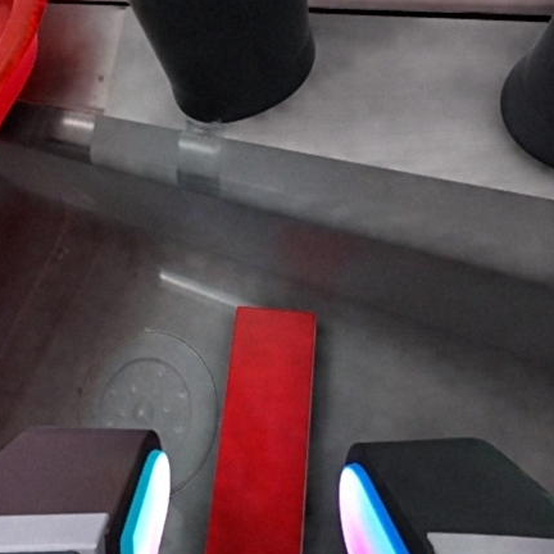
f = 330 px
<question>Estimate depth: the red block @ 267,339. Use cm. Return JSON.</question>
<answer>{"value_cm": 12.0}</answer>
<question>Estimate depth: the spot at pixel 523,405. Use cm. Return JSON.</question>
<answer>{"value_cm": 11.7}</answer>
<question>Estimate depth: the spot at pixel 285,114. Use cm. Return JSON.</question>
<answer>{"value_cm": 9.0}</answer>
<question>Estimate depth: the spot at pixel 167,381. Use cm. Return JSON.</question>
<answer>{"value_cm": 13.5}</answer>
